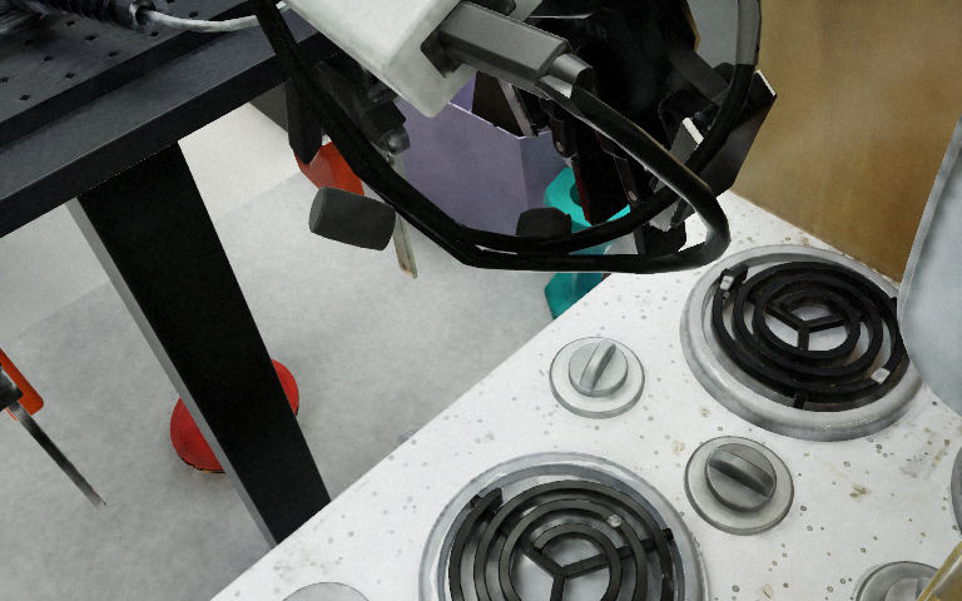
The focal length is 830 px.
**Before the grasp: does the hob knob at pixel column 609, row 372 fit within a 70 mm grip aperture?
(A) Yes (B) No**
A

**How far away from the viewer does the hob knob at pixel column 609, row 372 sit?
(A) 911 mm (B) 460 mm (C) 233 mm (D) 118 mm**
B

